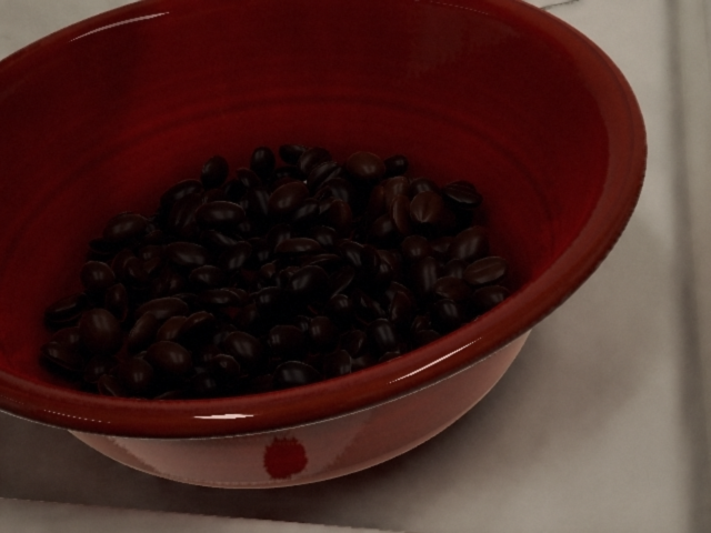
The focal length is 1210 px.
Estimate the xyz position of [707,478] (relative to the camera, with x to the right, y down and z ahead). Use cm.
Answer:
(7.0, 4.2, 24.1)

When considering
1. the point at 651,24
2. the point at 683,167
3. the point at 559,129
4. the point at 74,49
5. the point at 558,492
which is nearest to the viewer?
the point at 558,492

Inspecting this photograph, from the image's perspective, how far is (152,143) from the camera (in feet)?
1.039

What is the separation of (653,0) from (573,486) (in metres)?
0.215

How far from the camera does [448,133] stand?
1.009 ft

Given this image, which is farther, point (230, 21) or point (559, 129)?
point (230, 21)

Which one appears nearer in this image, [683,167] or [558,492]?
[558,492]

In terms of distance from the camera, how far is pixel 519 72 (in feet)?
0.940

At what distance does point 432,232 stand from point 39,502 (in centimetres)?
12.5

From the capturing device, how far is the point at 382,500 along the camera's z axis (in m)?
0.248

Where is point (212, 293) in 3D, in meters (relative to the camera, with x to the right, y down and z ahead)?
(-0.032, 0.006, 0.275)

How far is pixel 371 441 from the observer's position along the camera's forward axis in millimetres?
228

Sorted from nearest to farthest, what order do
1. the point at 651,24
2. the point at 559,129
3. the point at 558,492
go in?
the point at 558,492, the point at 559,129, the point at 651,24

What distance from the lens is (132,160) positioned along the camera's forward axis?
1.031 feet

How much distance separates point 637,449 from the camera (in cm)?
25.3

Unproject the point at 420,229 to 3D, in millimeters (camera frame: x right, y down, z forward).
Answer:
(16, -9, 298)

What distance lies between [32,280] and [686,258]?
158 millimetres

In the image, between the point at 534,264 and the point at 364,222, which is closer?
the point at 534,264

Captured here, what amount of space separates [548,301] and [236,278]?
0.363 ft

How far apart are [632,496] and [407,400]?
0.188ft

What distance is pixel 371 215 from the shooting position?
299mm

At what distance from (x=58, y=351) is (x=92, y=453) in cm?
2.4

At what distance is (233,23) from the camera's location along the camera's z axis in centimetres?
31.6
